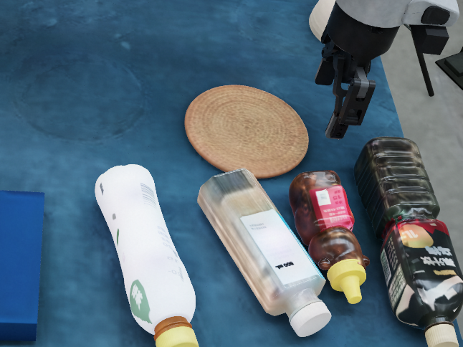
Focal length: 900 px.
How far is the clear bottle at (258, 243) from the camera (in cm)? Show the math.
Actual span ~ 7.0 cm
Opposite edges: (233, 260), (288, 225)
Span in pixels = sqrt((288 - 233)**2 + (260 - 225)**2) = 65 px
Depth = focal length * actual span / span in pixels = 900 * 7.0 / 65 = 96.9 cm
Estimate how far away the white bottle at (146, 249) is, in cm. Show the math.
Actual span ~ 5.6 cm
Opposite edges: (119, 259), (171, 240)
Span in pixels = sqrt((171 - 119)**2 + (259 - 240)**2) = 55 px
Depth = focal length * actual span / span in pixels = 900 * 5.6 / 55 = 91.6 cm
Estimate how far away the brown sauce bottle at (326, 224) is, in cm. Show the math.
Actual span ~ 6.3 cm
Opposite edges: (298, 234), (353, 215)
Span in pixels = sqrt((353 - 298)**2 + (234 - 215)**2) = 58 px
Depth = focal length * actual span / span in pixels = 900 * 6.3 / 58 = 97.8 cm
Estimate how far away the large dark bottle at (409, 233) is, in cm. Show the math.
Actual span ~ 6.8 cm
Opposite edges: (383, 241), (445, 224)
Span in pixels = sqrt((445 - 383)**2 + (241 - 224)**2) = 64 px
Depth = focal length * actual span / span in pixels = 900 * 6.8 / 64 = 95.6 cm
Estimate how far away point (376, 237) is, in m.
1.028
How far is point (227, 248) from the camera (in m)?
0.968
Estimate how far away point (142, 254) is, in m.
0.892
